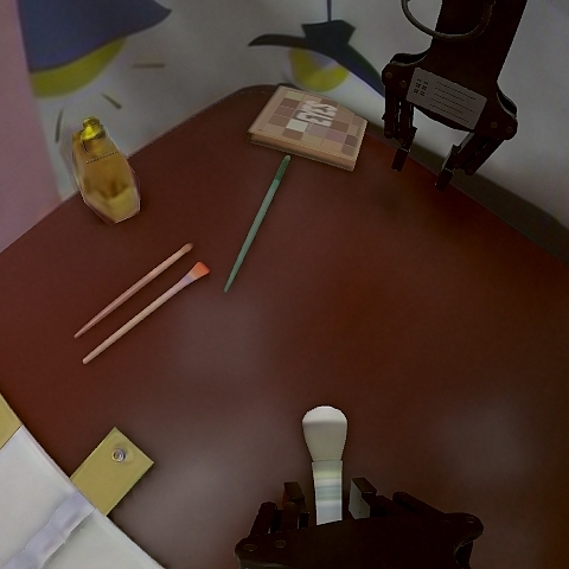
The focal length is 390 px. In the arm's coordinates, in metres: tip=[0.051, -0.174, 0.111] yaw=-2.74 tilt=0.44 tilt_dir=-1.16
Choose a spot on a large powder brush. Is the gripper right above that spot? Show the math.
Large powder brush: pixel (325, 421)
Where the gripper would land: (317, 497)
Gap right in the image ≈ 0.006 m
Gap up in the image ≈ 0.043 m
Image right, in the arm's axes = (cos(yaw), sin(yaw)) = (cos(-2.74), sin(-2.74)) = (-0.920, -0.391)
Image up, in the arm's axes = (-sin(yaw), cos(yaw)) = (0.391, -0.920)
Move = gap right × image right + gap up × image up = 0.006 × (-0.920, -0.391) + 0.043 × (0.391, -0.920) = (0.011, -0.042) m
Target = tip + move = (0.051, -0.174) + (0.011, -0.042) = (0.062, -0.216) m
Distance to move = √(0.011² + (-0.042)²) = 0.043 m
Lined up (within 0.02 m)? 0.043 ≥ 0.02, so no
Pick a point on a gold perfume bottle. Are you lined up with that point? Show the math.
Gold perfume bottle: pixel (103, 180)
Where the gripper would land: (317, 497)
Gap right in the image ≈ -0.140 m
Gap up in the image ≈ 0.201 m
Image right, in the arm's axes = (cos(yaw), sin(yaw)) = (cos(-2.74), sin(-2.74)) = (-0.920, -0.391)
Image up, in the arm's axes = (-sin(yaw), cos(yaw)) = (0.391, -0.920)
Move = gap right × image right + gap up × image up = -0.140 × (-0.920, -0.391) + 0.201 × (0.391, -0.920) = (0.207, -0.130) m
Target = tip + move = (0.051, -0.174) + (0.207, -0.130) = (0.258, -0.304) m
Distance to move = √(0.207² + (-0.130)²) = 0.244 m
Lined up (within 0.02 m)? 0.244 ≥ 0.02, so no
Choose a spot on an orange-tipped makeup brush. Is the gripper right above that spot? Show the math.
Orange-tipped makeup brush: pixel (183, 282)
Where the gripper would land: (317, 497)
Gap right in the image ≈ -0.081 m
Gap up in the image ≈ 0.140 m
Image right, in the arm's axes = (cos(yaw), sin(yaw)) = (cos(-2.74), sin(-2.74)) = (-0.920, -0.391)
Image up, in the arm's axes = (-sin(yaw), cos(yaw)) = (0.391, -0.920)
Move = gap right × image right + gap up × image up = -0.081 × (-0.920, -0.391) + 0.140 × (0.391, -0.920) = (0.129, -0.097) m
Target = tip + move = (0.051, -0.174) + (0.129, -0.097) = (0.180, -0.271) m
Distance to move = √(0.129² + (-0.097)²) = 0.161 m
Lined up (within 0.02 m)? 0.161 ≥ 0.02, so no
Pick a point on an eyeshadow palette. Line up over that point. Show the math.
Eyeshadow palette: pixel (294, 120)
Where the gripper would land: (317, 497)
Gap right in the image ≈ 0.011 m (as if seen from straight overhead; perspective puts the point's pixel left of the landing spot)
Gap up in the image ≈ 0.322 m
Image right, in the arm's axes = (cos(yaw), sin(yaw)) = (cos(-2.74), sin(-2.74)) = (-0.920, -0.391)
Image up, in the arm's axes = (-sin(yaw), cos(yaw)) = (0.391, -0.920)
Move = gap right × image right + gap up × image up = 0.011 × (-0.920, -0.391) + 0.322 × (0.391, -0.920) = (0.116, -0.301) m
Target = tip + move = (0.051, -0.174) + (0.116, -0.301) = (0.167, -0.475) m
Distance to move = √(0.116² + (-0.301)²) = 0.323 m
Already lined up (within 0.02 m)? 0.323 ≥ 0.02, so no
